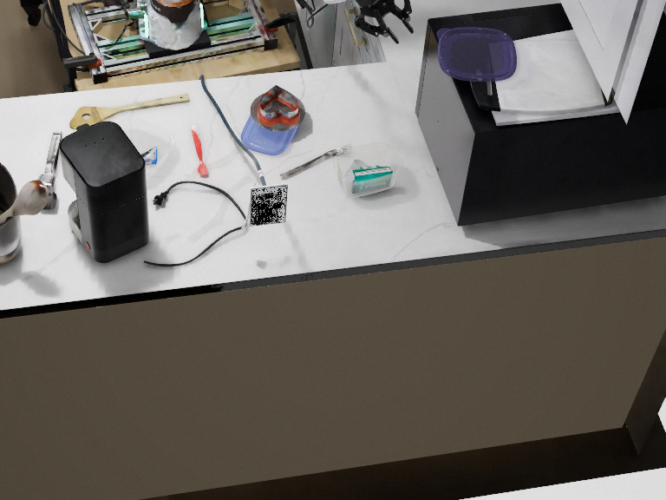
In this image, the depth of the clear container at (379, 156) is roughly 3.2 m.
The real-world distance between the wooden spatula at (104, 112) and the black silver coffee maker at (117, 198) is approximately 0.5 m.
Between the point at (586, 93) and the wooden spoon at (24, 206), the distance is 1.2 m.
From where the picture was taken, the purple lid at (491, 52) is about 3.0 m away.
The camera sees the wooden spoon at (24, 206) at a depth of 2.9 m.
Relative to the camera, the wooden spatula at (104, 112) sits at a depth of 3.3 m.
Depth-wise, of the point at (446, 205) and the point at (492, 457), the nearer is the point at (446, 205).
